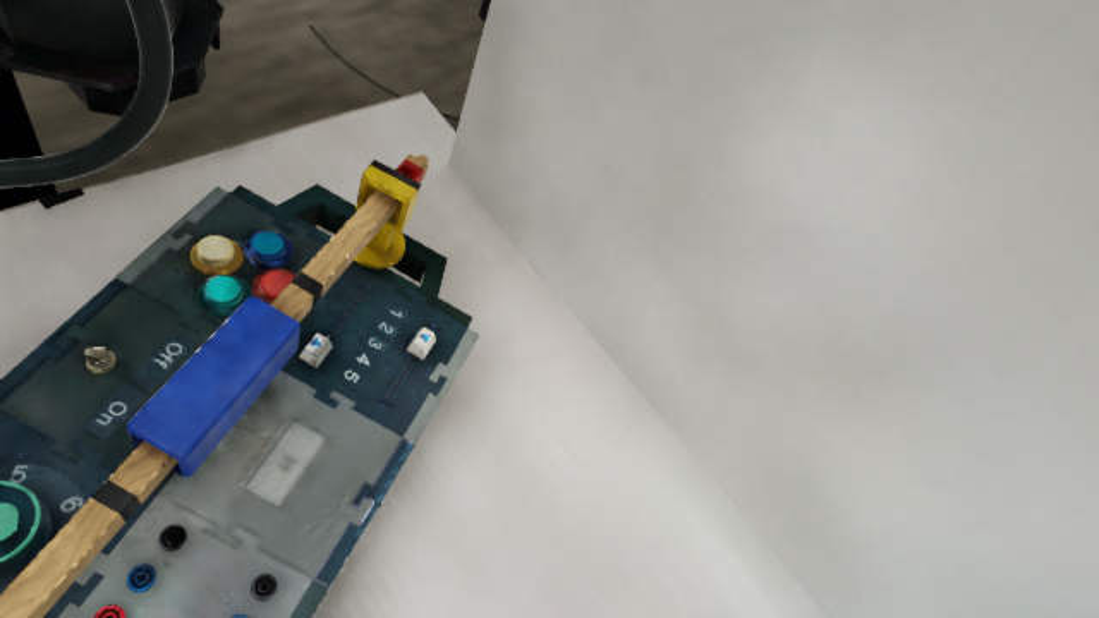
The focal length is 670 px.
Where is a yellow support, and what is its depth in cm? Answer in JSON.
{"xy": [394, 249], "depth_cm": 51.3}
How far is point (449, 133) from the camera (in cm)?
73.0
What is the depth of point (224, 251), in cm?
45.9
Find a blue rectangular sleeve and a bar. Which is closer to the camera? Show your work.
Blue rectangular sleeve: at (244, 347), depth ~ 36.5 cm
Bar: at (102, 526), depth ~ 30.8 cm
Depths: 30.8 < 36.5
Answer: bar
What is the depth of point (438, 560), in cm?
50.1
